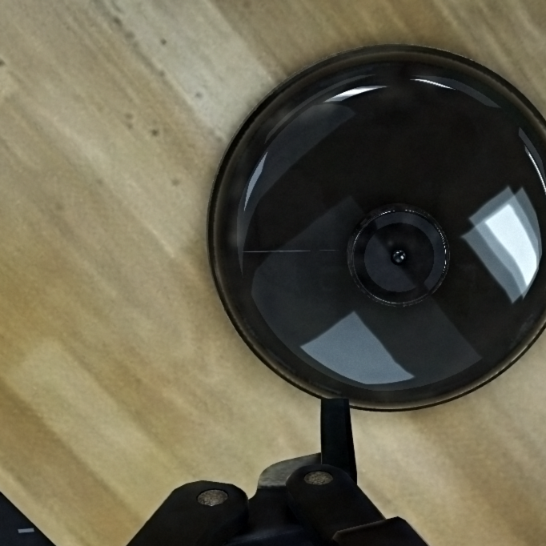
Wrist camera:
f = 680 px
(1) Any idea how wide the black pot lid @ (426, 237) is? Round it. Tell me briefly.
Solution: 12 cm
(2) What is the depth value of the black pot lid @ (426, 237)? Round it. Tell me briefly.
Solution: Roughly 20 cm from the viewpoint.
